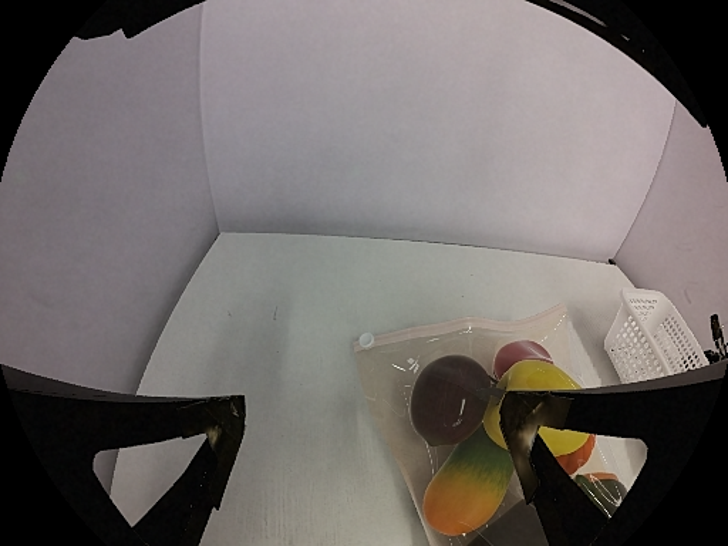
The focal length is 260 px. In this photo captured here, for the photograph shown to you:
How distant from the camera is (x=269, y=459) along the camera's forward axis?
0.589 feet

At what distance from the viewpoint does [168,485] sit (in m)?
0.130

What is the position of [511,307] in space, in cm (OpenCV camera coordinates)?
(23.5, 5.6, 36.5)

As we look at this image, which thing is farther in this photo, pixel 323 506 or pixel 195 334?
pixel 195 334

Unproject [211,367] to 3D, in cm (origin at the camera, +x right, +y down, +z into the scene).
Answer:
(-17.1, 10.6, 24.0)

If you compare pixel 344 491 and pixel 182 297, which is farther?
pixel 182 297

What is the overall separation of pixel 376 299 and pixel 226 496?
11.71 inches

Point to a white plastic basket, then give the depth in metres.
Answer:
(640,326), 0.205 metres

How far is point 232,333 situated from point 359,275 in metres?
0.199

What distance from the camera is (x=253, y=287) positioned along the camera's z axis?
34.2 centimetres

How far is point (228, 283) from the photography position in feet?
1.122

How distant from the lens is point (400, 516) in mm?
150

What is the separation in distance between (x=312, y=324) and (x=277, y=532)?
23.5 cm

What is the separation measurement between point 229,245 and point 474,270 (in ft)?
1.424

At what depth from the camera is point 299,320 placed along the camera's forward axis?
0.310 m

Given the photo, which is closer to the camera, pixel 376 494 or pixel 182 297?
pixel 376 494

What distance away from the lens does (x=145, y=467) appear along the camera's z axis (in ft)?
0.441

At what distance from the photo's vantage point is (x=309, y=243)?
1.431 ft
